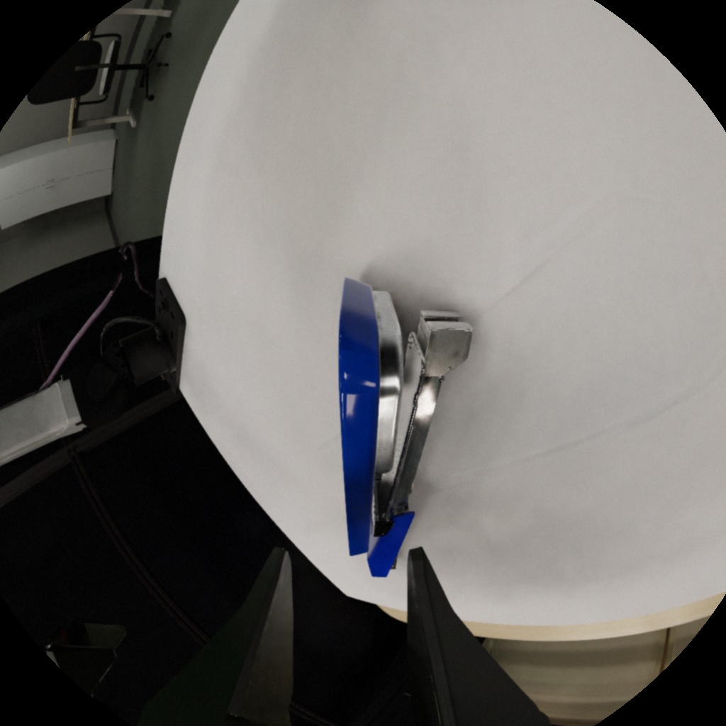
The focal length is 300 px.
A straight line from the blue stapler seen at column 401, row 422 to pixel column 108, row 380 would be 313 millimetres long.
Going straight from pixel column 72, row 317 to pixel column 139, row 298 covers 399 millimetres.
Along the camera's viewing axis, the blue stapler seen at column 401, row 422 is 113 millimetres out.
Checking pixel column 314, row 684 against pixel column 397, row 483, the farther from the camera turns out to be pixel column 314, row 684.
